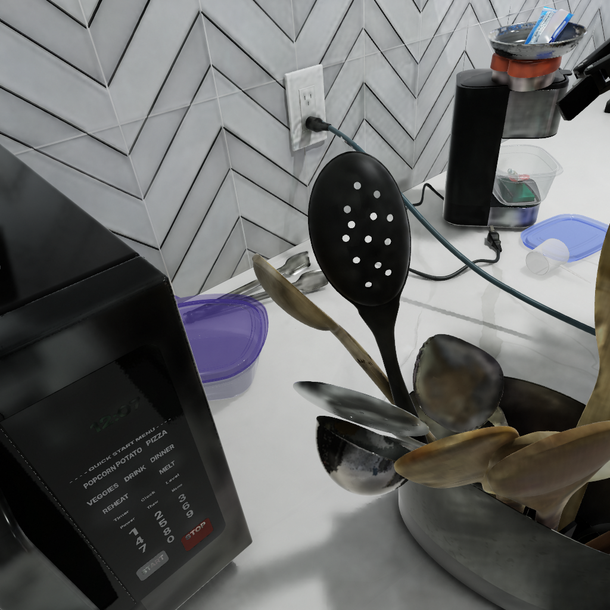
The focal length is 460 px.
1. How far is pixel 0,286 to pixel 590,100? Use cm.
Approx. 49.7 cm.
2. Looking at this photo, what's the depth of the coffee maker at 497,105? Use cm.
Approx. 74.8 cm.
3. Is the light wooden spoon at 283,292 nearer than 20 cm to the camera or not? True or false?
False.
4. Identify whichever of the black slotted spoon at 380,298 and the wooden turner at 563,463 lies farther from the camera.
The black slotted spoon.
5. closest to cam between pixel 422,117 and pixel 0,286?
Pixel 0,286.
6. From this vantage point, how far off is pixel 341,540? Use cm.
Approx. 44.9 cm.
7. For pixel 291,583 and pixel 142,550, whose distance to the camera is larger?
Pixel 291,583.
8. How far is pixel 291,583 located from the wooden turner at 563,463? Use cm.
Approx. 31.3 cm.
